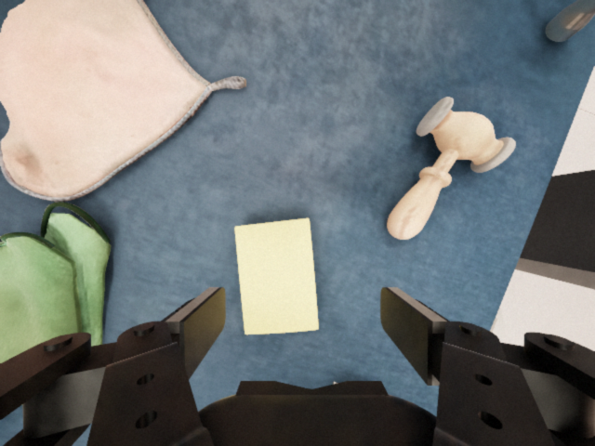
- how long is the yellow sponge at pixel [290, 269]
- ~0.099 m
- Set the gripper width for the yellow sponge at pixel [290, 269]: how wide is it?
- ~0.066 m
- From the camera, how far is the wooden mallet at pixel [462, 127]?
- ~0.159 m
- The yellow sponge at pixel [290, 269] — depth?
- ~0.172 m
